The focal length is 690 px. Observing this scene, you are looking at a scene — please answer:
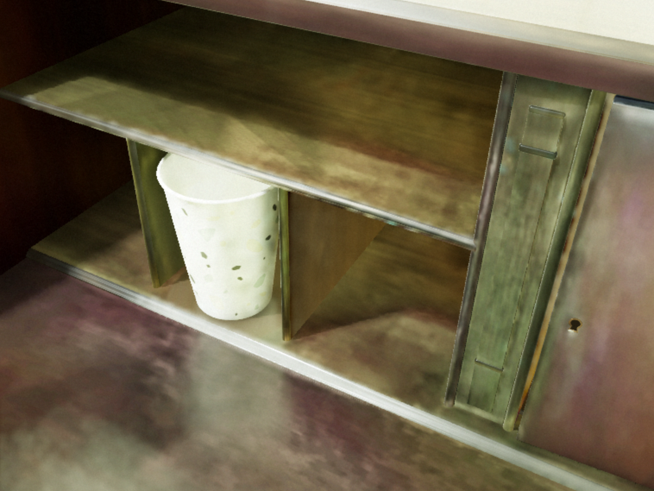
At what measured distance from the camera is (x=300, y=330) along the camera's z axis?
0.50 metres

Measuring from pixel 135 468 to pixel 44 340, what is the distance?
0.14 m

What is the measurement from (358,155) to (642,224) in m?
0.18

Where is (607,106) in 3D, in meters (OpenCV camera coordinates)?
(0.131, -0.065, 0.320)

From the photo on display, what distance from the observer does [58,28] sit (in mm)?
528

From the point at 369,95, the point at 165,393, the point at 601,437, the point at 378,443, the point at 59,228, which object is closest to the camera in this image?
the point at 601,437

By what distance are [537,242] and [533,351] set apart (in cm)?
7.2

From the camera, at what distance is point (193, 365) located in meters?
0.47

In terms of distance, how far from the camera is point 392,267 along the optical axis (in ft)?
1.82

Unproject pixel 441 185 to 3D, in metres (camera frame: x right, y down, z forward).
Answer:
(0.068, -0.035, 0.409)

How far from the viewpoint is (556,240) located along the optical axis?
34.0 cm

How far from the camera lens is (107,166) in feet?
2.04

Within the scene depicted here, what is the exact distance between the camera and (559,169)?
12.68 inches

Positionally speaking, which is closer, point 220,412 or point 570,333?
point 570,333

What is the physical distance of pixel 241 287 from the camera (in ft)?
1.58

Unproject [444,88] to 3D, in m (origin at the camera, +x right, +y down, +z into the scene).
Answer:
(0.089, -0.119, 0.520)

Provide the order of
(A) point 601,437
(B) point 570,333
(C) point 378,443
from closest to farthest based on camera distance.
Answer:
(B) point 570,333 < (A) point 601,437 < (C) point 378,443

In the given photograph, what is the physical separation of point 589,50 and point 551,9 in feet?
0.12

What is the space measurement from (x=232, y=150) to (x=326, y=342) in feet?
0.49

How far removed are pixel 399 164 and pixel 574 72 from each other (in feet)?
0.51

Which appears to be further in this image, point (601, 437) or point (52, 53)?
point (52, 53)

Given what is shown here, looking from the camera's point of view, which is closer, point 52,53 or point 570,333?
point 570,333

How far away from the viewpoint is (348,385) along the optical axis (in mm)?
457
